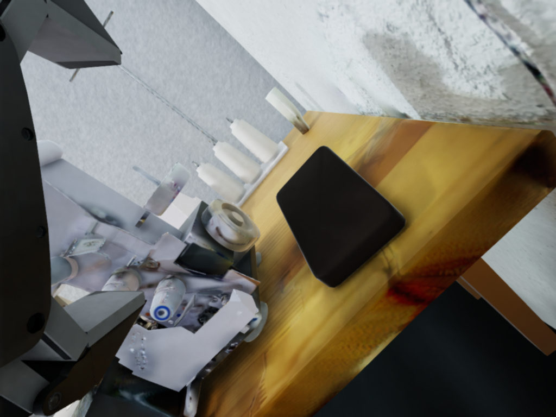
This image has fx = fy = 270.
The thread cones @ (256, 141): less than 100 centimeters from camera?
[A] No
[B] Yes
B
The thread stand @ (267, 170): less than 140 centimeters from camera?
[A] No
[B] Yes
B
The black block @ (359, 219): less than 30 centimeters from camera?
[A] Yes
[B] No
A
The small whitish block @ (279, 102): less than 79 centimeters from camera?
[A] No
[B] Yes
B
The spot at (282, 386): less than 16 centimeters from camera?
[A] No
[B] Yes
A
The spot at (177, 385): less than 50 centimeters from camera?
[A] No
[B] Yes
B
